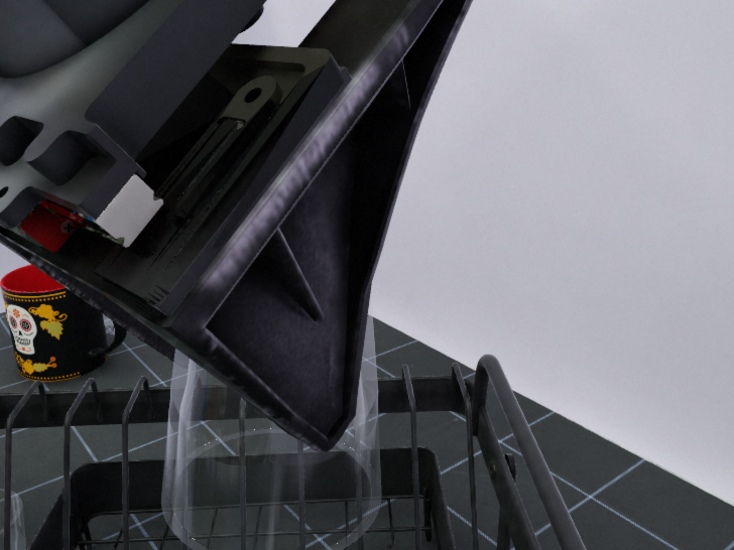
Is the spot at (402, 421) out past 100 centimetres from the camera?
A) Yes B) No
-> B
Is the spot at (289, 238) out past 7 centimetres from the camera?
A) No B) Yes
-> B
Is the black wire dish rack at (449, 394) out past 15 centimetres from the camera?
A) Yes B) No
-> A
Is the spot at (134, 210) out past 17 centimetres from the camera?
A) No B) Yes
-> A
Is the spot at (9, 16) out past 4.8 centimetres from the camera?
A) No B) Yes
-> B
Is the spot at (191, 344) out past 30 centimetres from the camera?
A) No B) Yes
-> A
